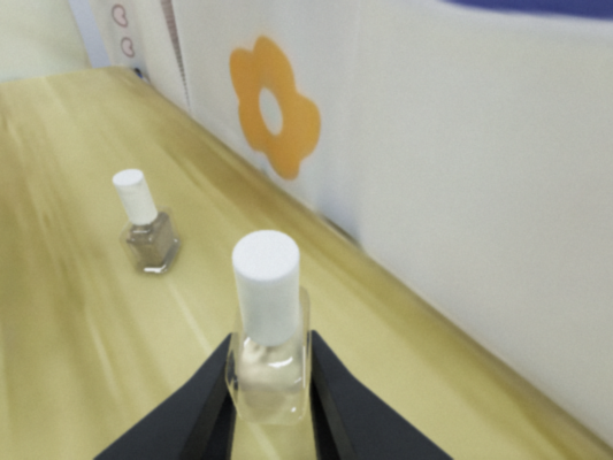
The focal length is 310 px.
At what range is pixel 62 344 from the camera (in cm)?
16.1

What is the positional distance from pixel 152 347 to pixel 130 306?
0.033m

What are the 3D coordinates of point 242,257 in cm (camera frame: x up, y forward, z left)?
(-0.6, 6.6, 1.4)

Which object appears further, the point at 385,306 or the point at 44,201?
the point at 44,201

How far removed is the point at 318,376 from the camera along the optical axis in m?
0.085

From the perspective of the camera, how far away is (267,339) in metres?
0.079

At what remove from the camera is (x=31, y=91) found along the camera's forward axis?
0.401 m

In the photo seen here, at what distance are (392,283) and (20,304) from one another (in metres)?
0.234

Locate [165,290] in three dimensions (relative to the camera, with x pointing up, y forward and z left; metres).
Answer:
(-0.039, 0.190, 0.091)

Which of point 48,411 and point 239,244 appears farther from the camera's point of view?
point 48,411

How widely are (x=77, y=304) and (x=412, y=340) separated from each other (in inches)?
7.93

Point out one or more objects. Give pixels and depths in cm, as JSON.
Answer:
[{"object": "white polish cap", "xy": [276, 312], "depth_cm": 7.1}, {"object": "glittery nail polish bottle", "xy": [163, 242], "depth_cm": 18.9}]

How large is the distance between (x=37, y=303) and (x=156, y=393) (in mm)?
101

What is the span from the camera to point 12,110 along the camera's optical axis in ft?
1.168

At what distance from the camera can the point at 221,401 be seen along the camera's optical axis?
78 mm

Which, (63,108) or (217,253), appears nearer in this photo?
(217,253)

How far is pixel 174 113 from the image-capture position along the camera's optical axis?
0.377 metres

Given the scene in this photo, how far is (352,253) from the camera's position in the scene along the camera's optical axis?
0.225 metres
